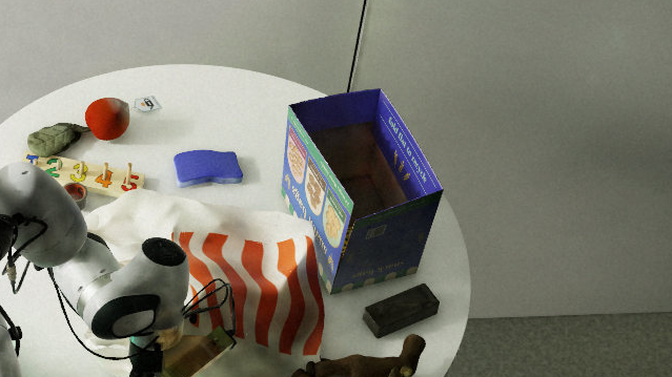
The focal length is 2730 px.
the small dark rectangular block at pixel (396, 314) camera range (meters): 4.60
the brown plush toy at pixel (391, 370)-the surface at (20, 249) closer to camera: surface at (20, 249)
camera proximity the blue block at pixel (183, 164) vs the surface at (614, 140): blue block at pixel (183, 164)
the surface at (184, 105) depth from viewpoint (meters): 4.89
